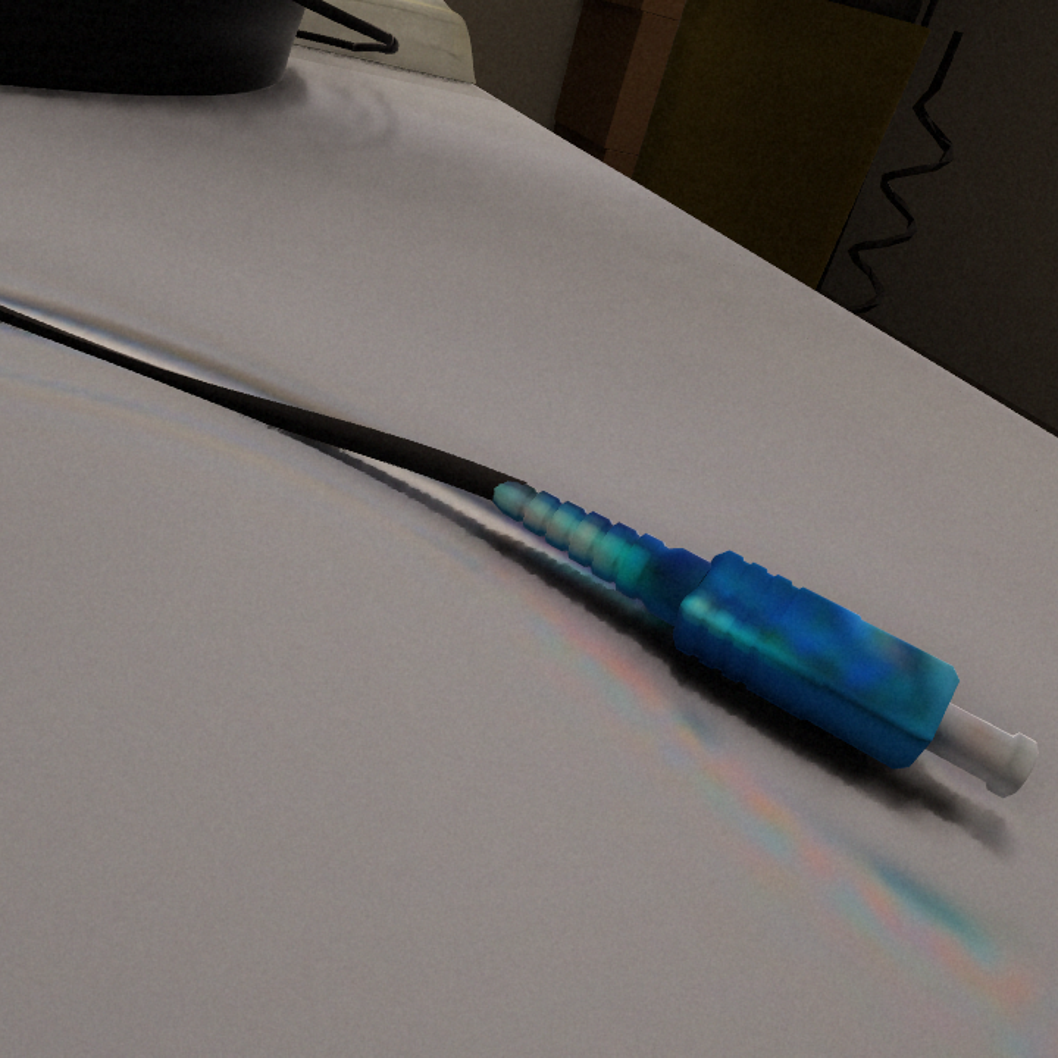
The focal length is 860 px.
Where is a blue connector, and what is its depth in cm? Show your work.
Location: (791, 625)
Edges: (493, 488), (1030, 774)
Apparent size = √((1030 − 493)² + (774 − 488)²) = 608 px
Physical size ≈ 5.4 cm
Depth = focal length × physical size ÷ apparent size = 860 × 5.4 ÷ 608 = 7.6 cm
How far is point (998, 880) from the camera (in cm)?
7.1
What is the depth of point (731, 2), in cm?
50.8
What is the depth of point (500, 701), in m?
0.075
